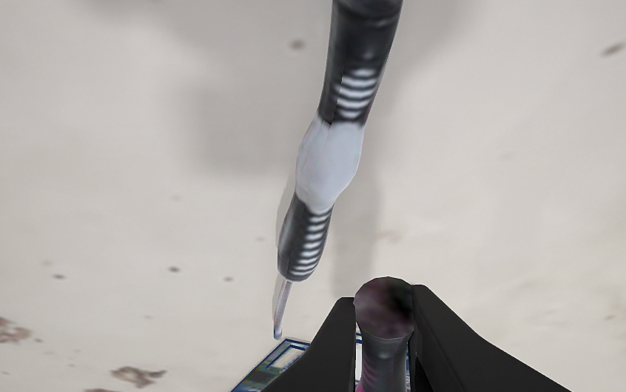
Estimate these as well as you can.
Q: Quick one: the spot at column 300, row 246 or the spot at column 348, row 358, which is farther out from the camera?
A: the spot at column 300, row 246
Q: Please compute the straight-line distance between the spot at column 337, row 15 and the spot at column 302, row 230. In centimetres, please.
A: 6.6 centimetres
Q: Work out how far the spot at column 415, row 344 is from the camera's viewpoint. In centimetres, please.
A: 14.5 centimetres
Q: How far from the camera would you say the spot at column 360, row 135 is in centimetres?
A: 17.2 centimetres
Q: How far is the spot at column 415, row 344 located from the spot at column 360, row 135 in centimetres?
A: 4.9 centimetres
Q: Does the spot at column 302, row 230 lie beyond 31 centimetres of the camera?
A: no
